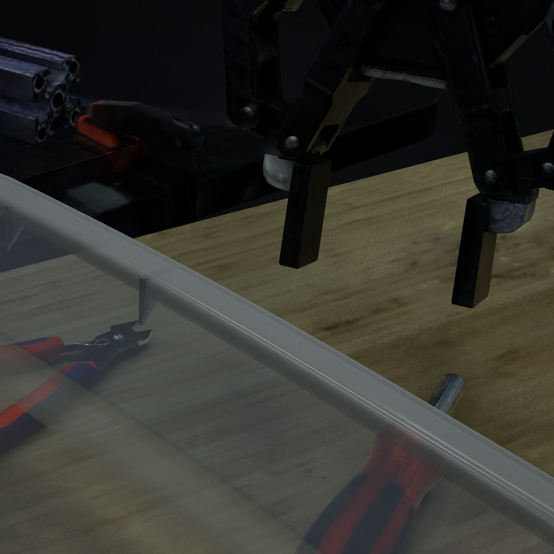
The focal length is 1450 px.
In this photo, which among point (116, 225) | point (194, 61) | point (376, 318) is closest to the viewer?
point (376, 318)

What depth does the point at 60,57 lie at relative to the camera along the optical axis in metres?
0.873

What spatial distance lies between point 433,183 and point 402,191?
0.022m

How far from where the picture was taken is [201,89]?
99.1 centimetres

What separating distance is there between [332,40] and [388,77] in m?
0.022

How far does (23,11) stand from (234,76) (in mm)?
678

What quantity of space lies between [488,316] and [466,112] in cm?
22.7

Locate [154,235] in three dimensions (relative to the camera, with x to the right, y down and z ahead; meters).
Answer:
(-0.063, -0.021, 0.745)

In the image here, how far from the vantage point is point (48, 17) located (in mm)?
1119

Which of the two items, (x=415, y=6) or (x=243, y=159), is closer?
(x=415, y=6)

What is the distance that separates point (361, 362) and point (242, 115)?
0.580 ft

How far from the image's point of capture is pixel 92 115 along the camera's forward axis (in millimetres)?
875

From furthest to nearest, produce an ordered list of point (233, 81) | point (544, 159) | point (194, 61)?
point (194, 61)
point (233, 81)
point (544, 159)

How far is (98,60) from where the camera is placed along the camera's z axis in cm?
103.7

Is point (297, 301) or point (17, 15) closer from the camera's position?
point (297, 301)

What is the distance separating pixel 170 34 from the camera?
3.584 ft

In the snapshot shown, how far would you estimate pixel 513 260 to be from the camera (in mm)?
724

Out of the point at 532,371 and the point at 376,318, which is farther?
the point at 376,318

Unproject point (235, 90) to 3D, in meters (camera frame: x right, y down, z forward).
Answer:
(-0.014, -0.064, 0.493)

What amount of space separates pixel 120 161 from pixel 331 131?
38.2 cm

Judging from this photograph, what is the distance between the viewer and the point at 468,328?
66.2 centimetres

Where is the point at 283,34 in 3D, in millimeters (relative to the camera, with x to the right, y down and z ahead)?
(5, -184, 1098)

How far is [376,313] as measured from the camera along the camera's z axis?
674mm
